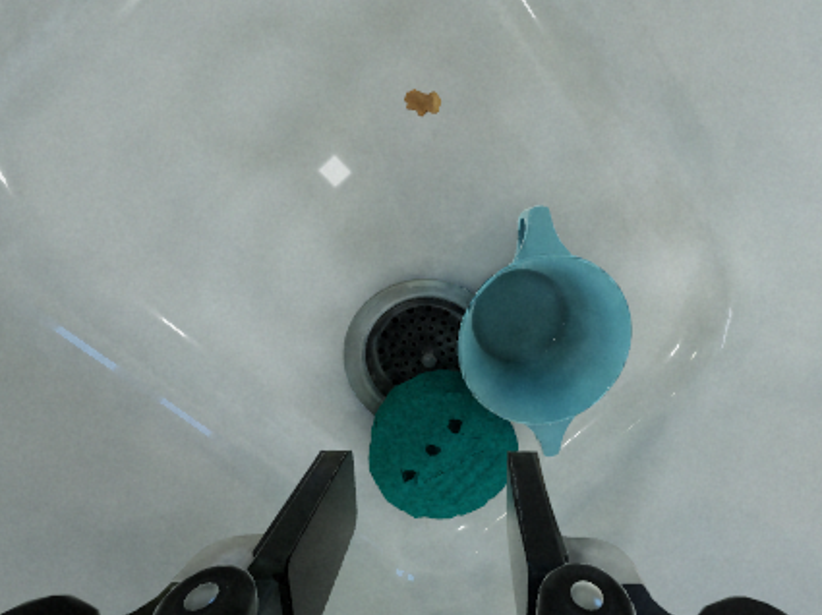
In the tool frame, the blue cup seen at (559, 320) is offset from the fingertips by 7.1 cm to the right, 0.0 cm up and 18.7 cm forward.
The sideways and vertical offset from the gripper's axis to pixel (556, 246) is 5.3 cm to the right and 5.2 cm up.
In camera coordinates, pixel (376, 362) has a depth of 29.6 cm.
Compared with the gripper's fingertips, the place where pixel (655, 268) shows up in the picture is higher.
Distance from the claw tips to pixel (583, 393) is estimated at 16.3 cm.
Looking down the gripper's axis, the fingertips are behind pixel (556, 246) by 12.3 cm.
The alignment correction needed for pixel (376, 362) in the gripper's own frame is 5.6 cm to the left and 3.1 cm down.
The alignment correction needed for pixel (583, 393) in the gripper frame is 7.7 cm to the right and 3.4 cm down.
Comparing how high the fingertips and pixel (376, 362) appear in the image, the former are lower.
